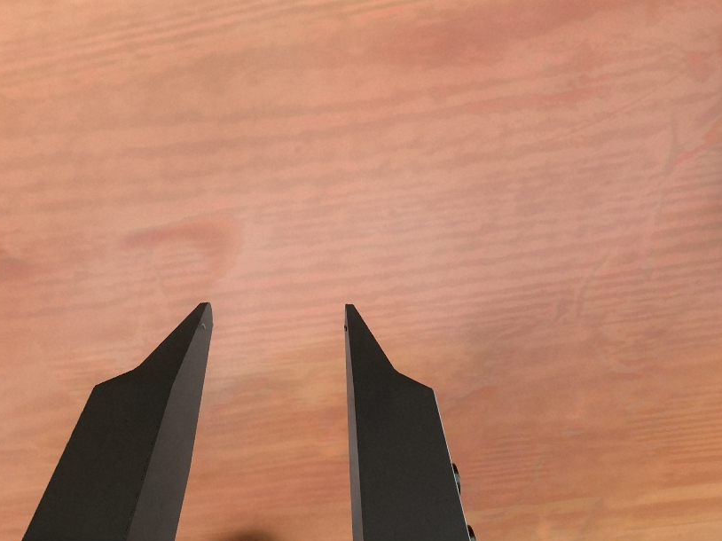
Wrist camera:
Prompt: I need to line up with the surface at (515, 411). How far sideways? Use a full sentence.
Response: Centering the tool tip on the surface at (515, 411) calls for a sideways translation of 78 mm right.

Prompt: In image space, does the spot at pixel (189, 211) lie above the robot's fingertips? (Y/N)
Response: Y.

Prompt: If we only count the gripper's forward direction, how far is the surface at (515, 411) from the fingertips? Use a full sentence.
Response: The forward offset of the surface at (515, 411) from the gripper's fingertips along the tool axis is 34 mm.

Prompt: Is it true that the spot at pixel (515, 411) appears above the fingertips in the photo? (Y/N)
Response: N.

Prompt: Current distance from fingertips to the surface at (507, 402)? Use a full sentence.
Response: From the fingertips, the distance to the surface at (507, 402) comes to 103 mm.

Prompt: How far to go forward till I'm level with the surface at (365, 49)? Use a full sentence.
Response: The gripper's remaining advance to be level with the surface at (365, 49) is 36 mm.

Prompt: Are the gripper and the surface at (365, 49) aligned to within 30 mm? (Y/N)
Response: N

